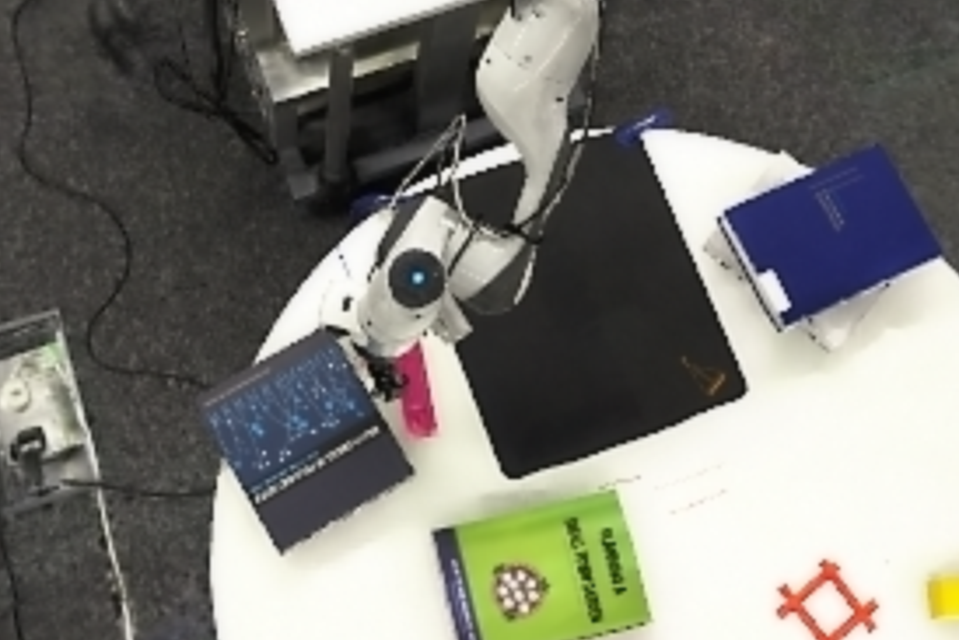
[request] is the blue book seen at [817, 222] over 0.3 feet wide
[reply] yes
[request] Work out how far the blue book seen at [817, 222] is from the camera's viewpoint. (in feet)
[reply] 7
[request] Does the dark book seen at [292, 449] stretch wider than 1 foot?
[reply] no
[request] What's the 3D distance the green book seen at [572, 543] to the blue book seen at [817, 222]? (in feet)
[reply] 2
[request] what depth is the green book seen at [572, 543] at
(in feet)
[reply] 7
